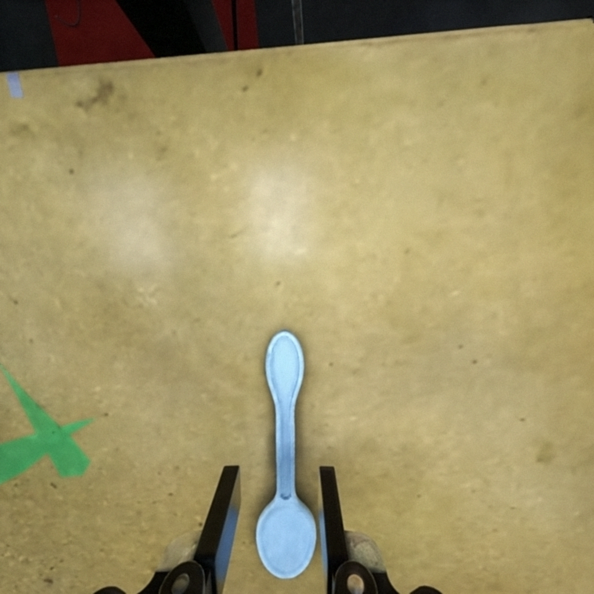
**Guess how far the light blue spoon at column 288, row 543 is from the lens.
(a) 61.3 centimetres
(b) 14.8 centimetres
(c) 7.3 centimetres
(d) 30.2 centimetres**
b

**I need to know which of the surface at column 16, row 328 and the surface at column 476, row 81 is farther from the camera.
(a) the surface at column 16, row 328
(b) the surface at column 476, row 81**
a

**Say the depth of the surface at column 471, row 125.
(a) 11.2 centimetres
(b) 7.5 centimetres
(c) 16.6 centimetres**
a

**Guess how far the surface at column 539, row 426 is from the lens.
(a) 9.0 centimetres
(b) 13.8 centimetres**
b

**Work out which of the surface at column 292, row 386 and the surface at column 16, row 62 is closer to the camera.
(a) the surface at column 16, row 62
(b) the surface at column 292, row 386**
b

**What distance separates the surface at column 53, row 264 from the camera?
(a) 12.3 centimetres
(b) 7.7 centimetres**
a

